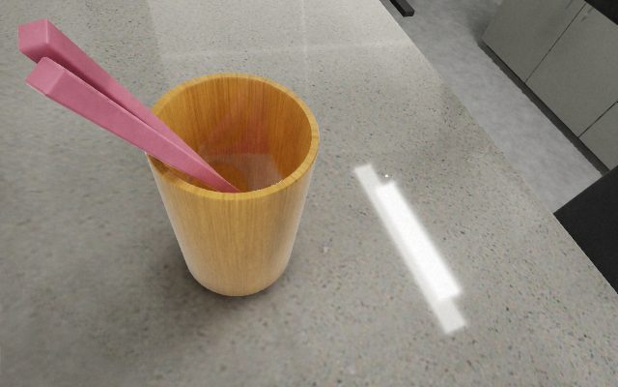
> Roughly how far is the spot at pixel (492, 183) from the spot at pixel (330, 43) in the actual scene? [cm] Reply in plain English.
25 centimetres
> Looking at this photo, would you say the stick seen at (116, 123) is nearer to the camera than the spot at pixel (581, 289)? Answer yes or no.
yes
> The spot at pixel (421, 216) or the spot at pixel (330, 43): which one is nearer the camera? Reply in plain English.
Closer: the spot at pixel (421, 216)
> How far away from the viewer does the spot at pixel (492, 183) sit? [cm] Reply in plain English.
Looks like 36 centimetres.
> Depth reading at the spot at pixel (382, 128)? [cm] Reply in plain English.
I'd estimate 38 centimetres.
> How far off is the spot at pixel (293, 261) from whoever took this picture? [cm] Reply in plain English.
Approximately 28 centimetres.
